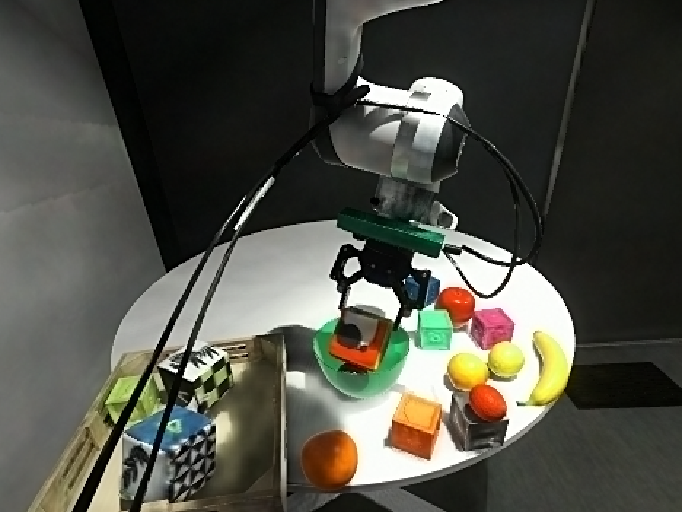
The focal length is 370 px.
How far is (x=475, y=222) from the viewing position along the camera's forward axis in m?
1.502

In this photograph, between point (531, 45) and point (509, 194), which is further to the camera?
point (509, 194)

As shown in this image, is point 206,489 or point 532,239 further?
point 532,239

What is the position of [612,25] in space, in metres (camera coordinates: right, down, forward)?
(0.835, -0.706, 1.195)

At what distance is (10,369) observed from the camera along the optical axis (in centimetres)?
72.0

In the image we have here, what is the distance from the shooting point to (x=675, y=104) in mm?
1299

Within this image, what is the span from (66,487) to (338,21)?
0.605 meters

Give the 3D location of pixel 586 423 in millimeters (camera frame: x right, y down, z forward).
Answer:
(902, 621, 1366)

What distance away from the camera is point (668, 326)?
1.697 meters

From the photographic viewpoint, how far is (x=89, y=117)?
1.044m

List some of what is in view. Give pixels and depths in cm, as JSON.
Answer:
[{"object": "orange cube", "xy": [417, 412], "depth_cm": 48.9}, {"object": "orange fruit", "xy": [321, 452], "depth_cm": 42.2}, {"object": "pink cube", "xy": [488, 323], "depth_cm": 66.2}, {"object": "yellow banana", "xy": [551, 355], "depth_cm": 60.0}, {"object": "gray cube", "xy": [478, 436], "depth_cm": 48.2}]

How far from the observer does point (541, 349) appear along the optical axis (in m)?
0.635

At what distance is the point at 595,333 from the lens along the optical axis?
1704 millimetres

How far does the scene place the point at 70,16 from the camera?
3.297 ft

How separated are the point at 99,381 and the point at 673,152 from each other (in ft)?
6.625

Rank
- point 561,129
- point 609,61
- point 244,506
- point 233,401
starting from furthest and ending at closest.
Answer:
point 561,129, point 609,61, point 233,401, point 244,506

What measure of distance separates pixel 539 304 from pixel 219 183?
3.886 ft

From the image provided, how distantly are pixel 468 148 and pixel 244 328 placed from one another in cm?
106.0
